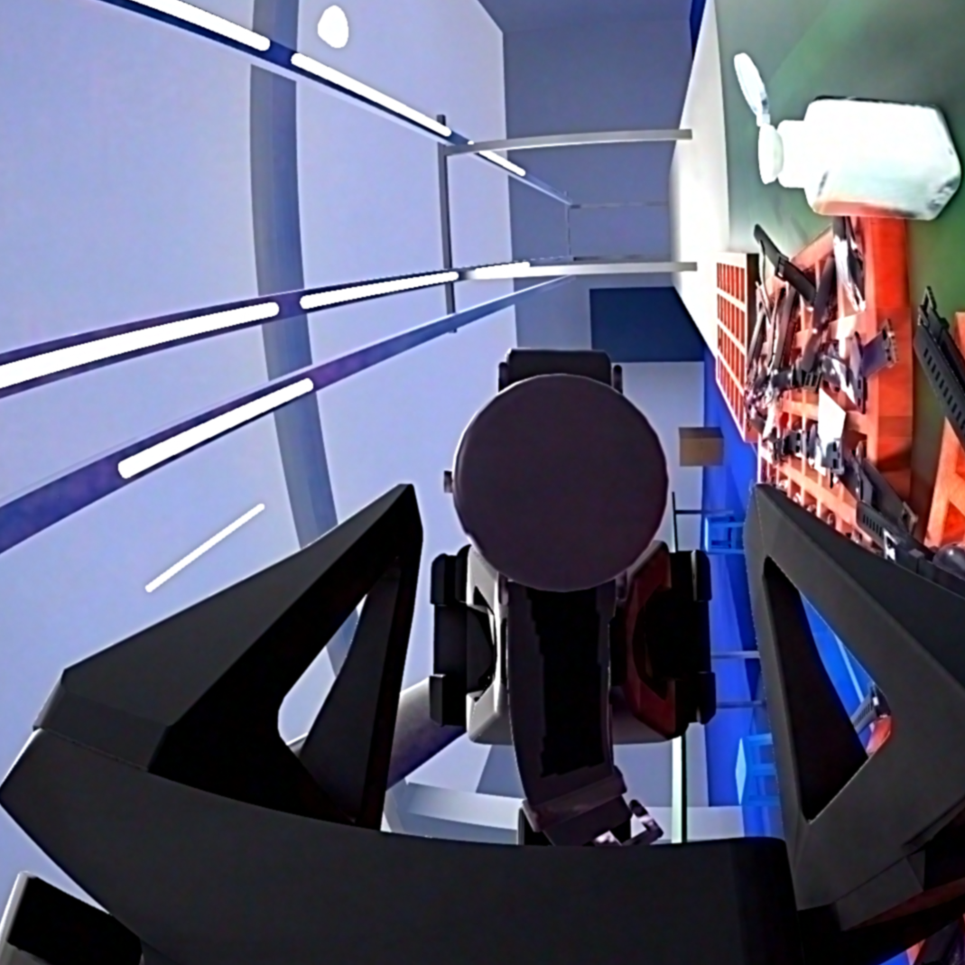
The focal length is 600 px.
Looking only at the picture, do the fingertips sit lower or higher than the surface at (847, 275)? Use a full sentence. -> In the picture, the fingertips appear lower than the surface at (847, 275).
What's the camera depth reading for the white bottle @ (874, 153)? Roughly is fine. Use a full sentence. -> The depth of the white bottle @ (874, 153) is 29 centimetres.
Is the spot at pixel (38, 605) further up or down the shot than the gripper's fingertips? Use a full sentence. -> In the shot, the spot at pixel (38, 605) appears further down.
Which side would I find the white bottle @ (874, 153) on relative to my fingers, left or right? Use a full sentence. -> To reach the white bottle @ (874, 153), the hand has to go right.
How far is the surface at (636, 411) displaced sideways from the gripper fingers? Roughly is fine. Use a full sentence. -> The TCP must translate sideways to align with the surface at (636, 411), by 1 centimetre to the right.
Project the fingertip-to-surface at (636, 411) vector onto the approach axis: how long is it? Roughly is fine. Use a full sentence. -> Moving straight along its axis, the tool tip reaches the level of the surface at (636, 411) after 2 centimetres.
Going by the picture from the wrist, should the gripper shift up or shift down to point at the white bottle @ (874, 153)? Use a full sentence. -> To aim directly at the white bottle @ (874, 153), the end effector must shift, in its own camera frame, up.
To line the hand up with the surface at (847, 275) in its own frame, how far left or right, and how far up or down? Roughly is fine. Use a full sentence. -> To line the gripper up with the surface at (847, 275) in its own frame, it should move 20 centimetres to the right and 6 centimetres down.
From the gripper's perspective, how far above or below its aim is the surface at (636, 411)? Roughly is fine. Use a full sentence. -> The gripper's vertical error to the surface at (636, 411), expressed in its own frame, is 1 centimetre up.
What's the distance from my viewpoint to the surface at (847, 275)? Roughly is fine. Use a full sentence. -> Seen from the camera, the surface at (847, 275) lies at a depth of 42 centimetres.
